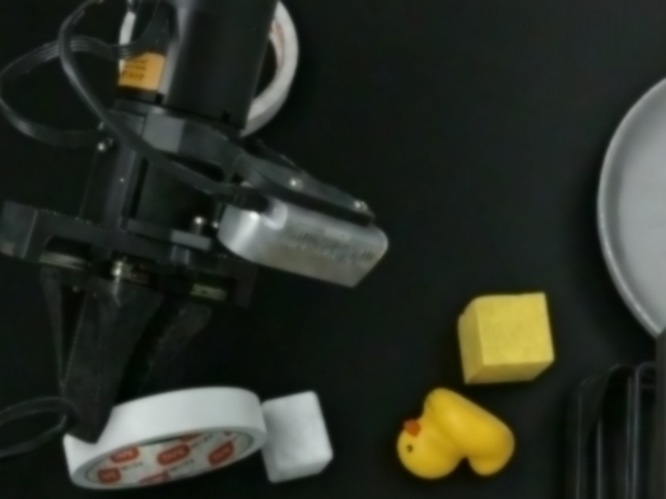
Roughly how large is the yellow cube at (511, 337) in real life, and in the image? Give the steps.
Real span ≈ 4.7 cm
Edge pixels: (459, 341), (551, 334)
Span in the image = √((551 - 459)² + (341 - 334)²) = 92 px
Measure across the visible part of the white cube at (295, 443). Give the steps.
Real span ≈ 4.1 cm
Edge pixels: (283, 397), (303, 475)
Span in the image = √((303 - 283)² + (475 - 397)²) = 81 px
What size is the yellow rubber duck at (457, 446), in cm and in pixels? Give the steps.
Real span ≈ 4.8 cm
Edge pixels: (413, 420), (497, 470)
Span in the image = √((497 - 413)² + (470 - 420)²) = 98 px
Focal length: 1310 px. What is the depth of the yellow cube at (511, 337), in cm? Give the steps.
Distance = focal length · real span / span in the image = 1310 · 4.7 / 92 = 66.9 cm
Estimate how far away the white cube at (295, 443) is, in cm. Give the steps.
Distance = focal length · real span / span in the image = 1310 · 4.1 / 81 = 66.3 cm
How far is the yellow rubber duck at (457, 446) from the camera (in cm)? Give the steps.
Distance = focal length · real span / span in the image = 1310 · 4.8 / 98 = 64.2 cm
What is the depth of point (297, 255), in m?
0.509
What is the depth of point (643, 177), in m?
0.692
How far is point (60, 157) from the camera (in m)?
0.688
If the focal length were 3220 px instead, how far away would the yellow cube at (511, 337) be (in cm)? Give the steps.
Distance = focal length · real span / span in the image = 3220 · 4.7 / 92 = 164.5 cm
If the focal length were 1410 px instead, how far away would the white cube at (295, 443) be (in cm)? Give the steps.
Distance = focal length · real span / span in the image = 1410 · 4.1 / 81 = 71.4 cm
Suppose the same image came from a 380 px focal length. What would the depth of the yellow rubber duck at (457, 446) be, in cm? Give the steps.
Distance = focal length · real span / span in the image = 380 · 4.8 / 98 = 18.6 cm
